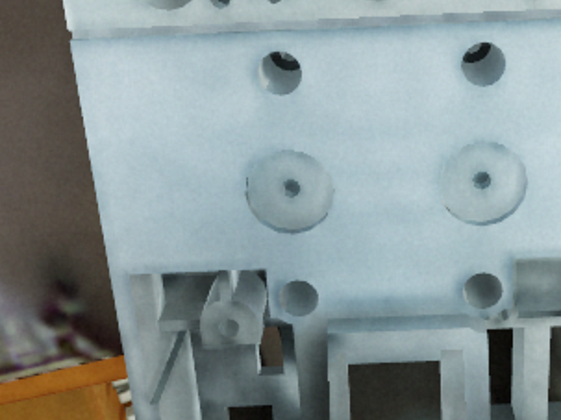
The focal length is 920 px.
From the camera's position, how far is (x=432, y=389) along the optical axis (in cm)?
18.5

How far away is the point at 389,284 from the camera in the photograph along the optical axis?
4.86 inches

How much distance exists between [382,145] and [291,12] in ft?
0.065

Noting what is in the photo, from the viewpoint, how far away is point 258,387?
0.159 meters

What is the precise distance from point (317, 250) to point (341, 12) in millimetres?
31

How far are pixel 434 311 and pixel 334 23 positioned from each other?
0.041 m

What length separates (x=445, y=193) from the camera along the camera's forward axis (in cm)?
12.0

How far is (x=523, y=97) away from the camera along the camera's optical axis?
113 mm

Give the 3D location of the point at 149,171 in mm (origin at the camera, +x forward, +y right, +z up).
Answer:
(121, -17, 5)

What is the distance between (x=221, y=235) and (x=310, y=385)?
0.025 m

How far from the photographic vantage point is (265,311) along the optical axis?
0.459 feet

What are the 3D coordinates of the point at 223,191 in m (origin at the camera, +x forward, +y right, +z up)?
(0.121, -0.007, 0.002)

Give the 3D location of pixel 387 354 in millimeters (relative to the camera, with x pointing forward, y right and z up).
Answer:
(121, 14, -19)

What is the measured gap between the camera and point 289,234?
12.2cm

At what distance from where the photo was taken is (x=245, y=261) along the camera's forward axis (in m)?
0.124

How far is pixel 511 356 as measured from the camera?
160 mm
